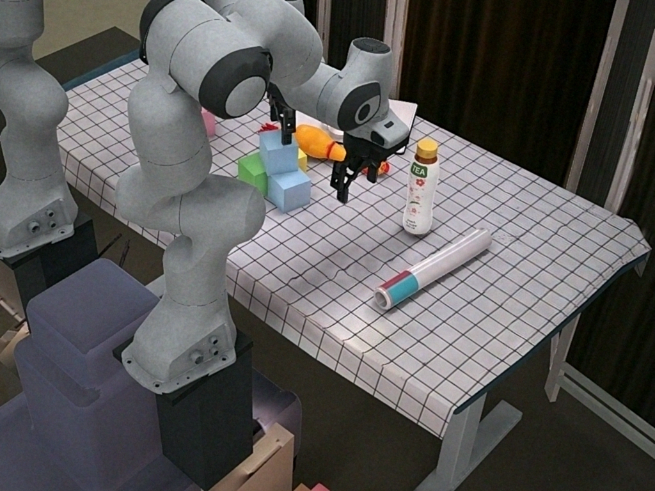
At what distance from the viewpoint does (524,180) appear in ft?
7.200

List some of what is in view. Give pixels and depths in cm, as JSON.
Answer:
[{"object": "white bottle", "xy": [415, 222], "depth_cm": 199.6}, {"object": "blue cube", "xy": [281, 189], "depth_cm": 202.8}]

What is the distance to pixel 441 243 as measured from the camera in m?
2.013

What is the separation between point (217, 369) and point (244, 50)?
688 mm

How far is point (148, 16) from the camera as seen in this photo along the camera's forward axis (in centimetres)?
128.0

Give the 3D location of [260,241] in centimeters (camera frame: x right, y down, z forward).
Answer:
(-14.6, -0.8, 199.0)

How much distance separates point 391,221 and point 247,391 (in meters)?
0.501

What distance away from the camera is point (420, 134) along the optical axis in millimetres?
2314

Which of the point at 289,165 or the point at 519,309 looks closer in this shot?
the point at 519,309

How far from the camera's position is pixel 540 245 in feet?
6.644

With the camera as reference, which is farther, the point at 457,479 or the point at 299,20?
the point at 457,479

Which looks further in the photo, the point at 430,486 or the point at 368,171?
the point at 430,486

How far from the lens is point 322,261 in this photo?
1.956m

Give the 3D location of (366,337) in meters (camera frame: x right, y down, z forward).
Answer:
(0.077, 0.180, 1.802)

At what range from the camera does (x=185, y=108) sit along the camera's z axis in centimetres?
128.9

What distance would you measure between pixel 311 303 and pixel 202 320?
0.283 metres

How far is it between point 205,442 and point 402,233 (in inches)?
24.32

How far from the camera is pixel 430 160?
1894 mm
